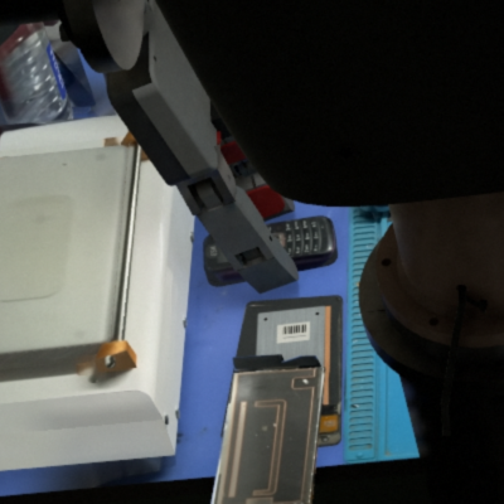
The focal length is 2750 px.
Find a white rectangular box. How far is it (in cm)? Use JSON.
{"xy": [93, 330], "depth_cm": 213.1}
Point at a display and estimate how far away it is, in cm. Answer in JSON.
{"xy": [266, 334], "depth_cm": 225.0}
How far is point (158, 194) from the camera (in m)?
2.246
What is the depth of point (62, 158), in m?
2.277
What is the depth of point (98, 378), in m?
2.119
